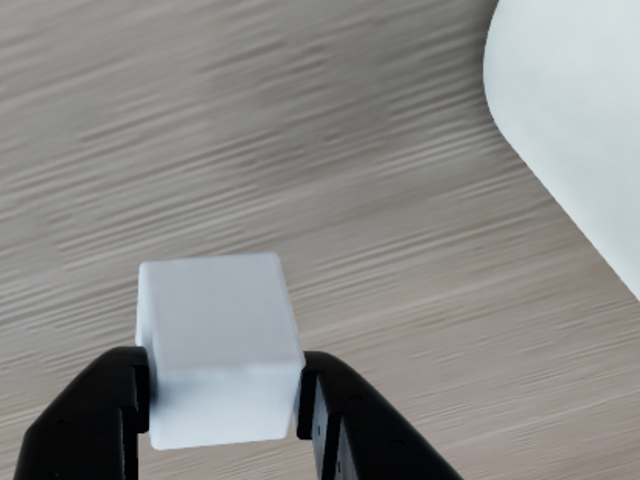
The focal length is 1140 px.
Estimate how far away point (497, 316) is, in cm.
22.2
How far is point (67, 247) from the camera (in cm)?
19.2
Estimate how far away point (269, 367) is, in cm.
14.8
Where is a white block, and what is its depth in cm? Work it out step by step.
Pixel: (218, 368)
Endpoints: (211, 256), (229, 442)
Span in the image = √((229 - 211)² + (442 - 256)²) = 187 px
Physical span ≈ 2.6 cm
Distance = focal length · physical span / span in the image = 1140 · 2.6 / 187 = 15.9 cm
